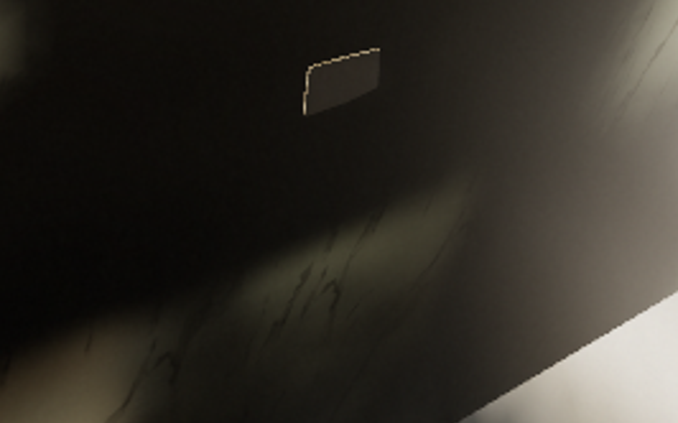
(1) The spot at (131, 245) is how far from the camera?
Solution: 1.28 metres
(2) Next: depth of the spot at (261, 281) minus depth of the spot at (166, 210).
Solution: 0.24 metres
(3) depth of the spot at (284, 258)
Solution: 1.52 metres
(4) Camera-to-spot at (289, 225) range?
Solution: 1.47 metres
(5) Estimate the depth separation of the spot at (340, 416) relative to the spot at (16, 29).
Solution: 1.02 metres
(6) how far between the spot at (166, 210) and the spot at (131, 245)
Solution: 0.06 metres
